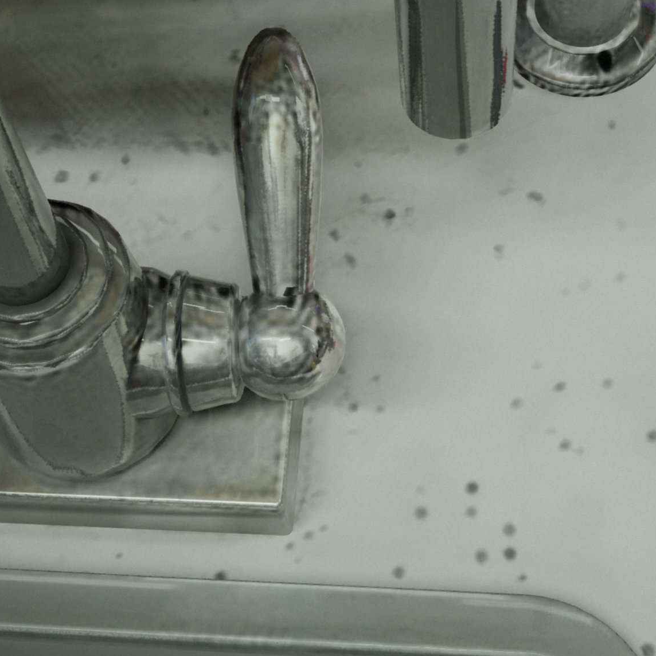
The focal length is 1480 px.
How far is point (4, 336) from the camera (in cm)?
27.5
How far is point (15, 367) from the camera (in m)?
0.278
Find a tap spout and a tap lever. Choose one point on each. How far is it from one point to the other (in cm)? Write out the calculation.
Tap spout: pixel (434, 15), depth ≈ 20.8 cm
Tap lever: pixel (288, 358), depth ≈ 29.6 cm
Offset across the image ≈ 5.6 cm
Depth offset = 29.6 - 20.8 = 8.8 cm
Distance = sqrt(offset across the image^2 + depth offset^2) = sqrt(5.6^2 + 8.8^2) = 10.4 cm
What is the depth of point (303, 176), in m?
0.294
